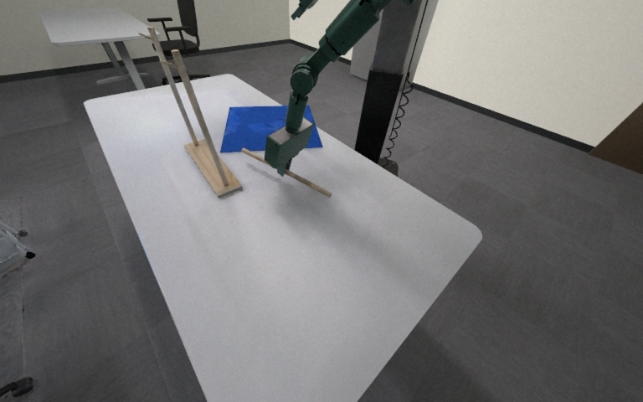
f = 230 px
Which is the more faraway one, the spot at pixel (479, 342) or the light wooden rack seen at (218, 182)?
spot at pixel (479, 342)
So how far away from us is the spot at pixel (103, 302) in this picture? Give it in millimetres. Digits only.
1173
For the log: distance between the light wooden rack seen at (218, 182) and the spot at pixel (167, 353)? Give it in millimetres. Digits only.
891
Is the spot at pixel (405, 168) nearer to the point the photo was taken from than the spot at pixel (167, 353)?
No
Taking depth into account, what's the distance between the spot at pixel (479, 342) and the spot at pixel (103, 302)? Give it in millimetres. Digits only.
1918
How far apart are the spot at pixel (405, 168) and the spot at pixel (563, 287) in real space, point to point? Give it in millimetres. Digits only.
1293
